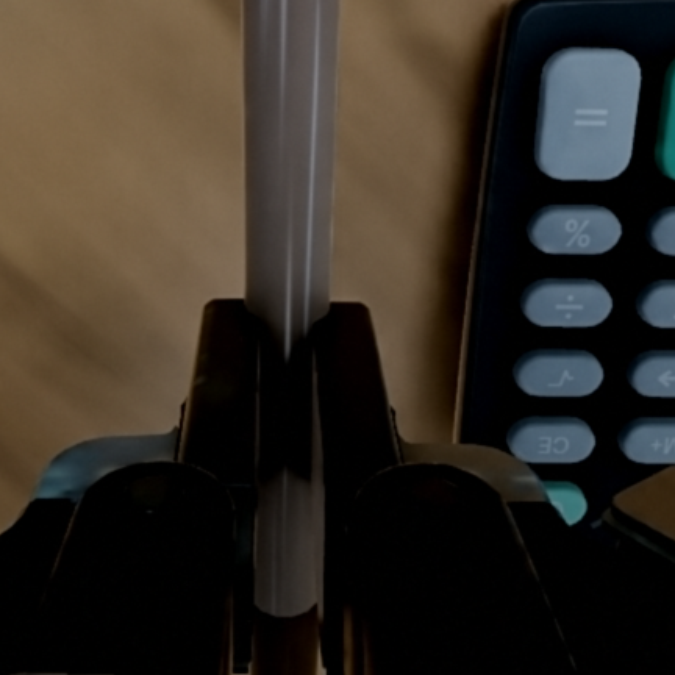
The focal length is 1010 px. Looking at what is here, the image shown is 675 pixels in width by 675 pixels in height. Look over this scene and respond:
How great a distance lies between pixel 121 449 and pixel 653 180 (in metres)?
0.128

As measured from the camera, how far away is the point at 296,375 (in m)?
0.113

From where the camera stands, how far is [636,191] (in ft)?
0.612

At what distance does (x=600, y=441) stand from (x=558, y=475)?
0.011m

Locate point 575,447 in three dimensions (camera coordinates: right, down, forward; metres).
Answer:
(0.046, 0.021, 0.202)

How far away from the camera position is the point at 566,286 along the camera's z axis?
0.620 feet

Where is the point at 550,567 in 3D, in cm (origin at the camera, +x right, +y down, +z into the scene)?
(1.6, 1.7, 7.9)

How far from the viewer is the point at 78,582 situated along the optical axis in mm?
67

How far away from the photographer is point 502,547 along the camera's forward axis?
0.236 ft

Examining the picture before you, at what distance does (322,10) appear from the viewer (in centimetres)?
9.2

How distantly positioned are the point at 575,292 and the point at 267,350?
9.4 centimetres

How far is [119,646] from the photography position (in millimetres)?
62

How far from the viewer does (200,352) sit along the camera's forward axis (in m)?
0.103

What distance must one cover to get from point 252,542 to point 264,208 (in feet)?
0.111

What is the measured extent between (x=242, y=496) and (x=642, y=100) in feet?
0.415

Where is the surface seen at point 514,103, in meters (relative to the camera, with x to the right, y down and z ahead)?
(0.031, -0.041, 0.178)

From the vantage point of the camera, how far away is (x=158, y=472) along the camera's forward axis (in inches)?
3.09
